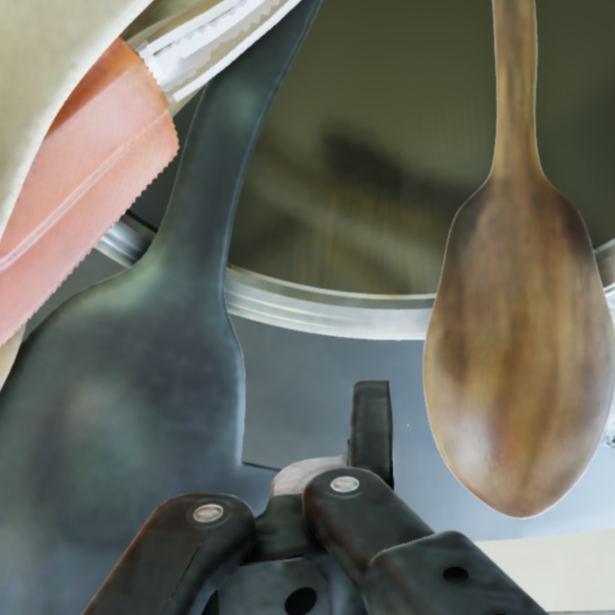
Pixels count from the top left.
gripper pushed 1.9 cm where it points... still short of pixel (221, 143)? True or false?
True
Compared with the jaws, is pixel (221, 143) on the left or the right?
Left
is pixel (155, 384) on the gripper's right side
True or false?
False
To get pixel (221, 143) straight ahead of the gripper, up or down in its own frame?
Up
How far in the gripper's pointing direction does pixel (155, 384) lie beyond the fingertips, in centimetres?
1.4 cm
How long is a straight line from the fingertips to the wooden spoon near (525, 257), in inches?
1.3 in
